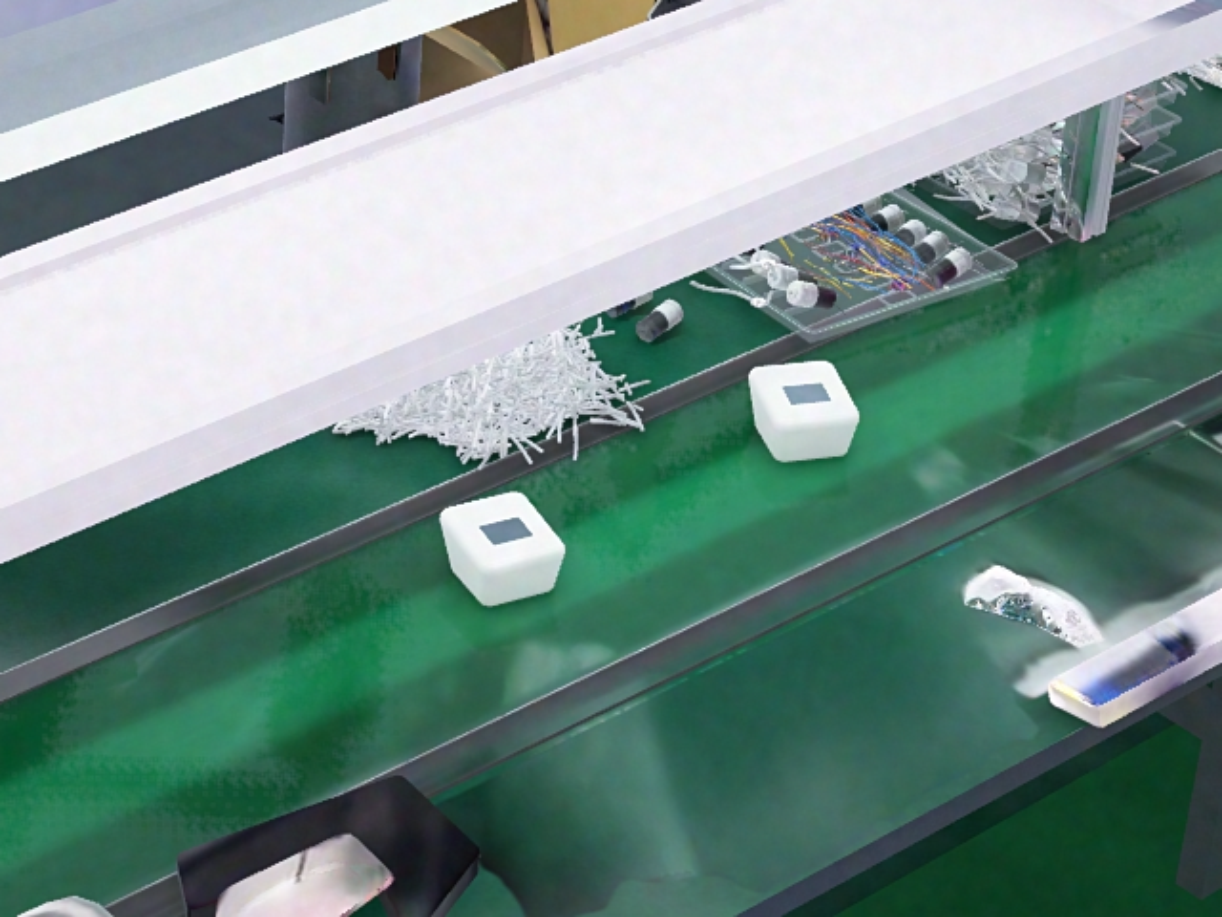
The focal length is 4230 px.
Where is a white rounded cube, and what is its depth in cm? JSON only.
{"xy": [485, 541], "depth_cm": 414.0}
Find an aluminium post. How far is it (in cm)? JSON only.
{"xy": [1087, 213], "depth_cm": 482.0}
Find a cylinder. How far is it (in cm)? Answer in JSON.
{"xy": [646, 331], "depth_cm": 457.2}
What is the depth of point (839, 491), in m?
4.37
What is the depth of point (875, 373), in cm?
456.9
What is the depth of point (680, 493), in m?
4.34
